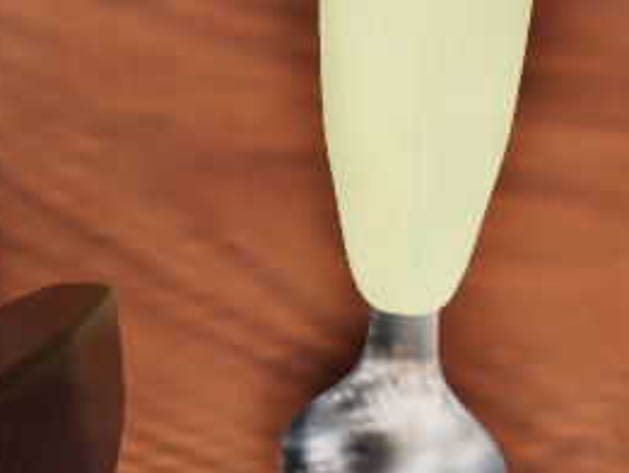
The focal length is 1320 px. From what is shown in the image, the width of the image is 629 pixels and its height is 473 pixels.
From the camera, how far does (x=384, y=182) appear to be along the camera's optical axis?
141 millimetres

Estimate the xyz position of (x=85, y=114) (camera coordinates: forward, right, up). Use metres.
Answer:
(0.155, -0.027, 0.014)

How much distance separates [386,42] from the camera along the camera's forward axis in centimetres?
12.8

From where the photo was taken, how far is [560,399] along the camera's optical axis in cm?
18.3

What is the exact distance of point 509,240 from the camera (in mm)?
165

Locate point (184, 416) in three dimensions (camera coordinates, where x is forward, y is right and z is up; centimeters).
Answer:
(18.6, -1.8, -2.5)

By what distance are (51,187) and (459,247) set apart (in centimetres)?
5.0

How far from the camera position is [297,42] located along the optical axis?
5.83 inches

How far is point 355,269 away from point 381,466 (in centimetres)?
3.2

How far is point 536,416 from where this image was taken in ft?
0.606

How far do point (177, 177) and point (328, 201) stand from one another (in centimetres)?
1.9

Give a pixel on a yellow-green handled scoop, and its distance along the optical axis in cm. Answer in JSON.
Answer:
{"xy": [422, 102], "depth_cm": 13.3}

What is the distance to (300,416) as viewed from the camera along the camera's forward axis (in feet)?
0.566

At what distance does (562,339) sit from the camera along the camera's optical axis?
176 mm
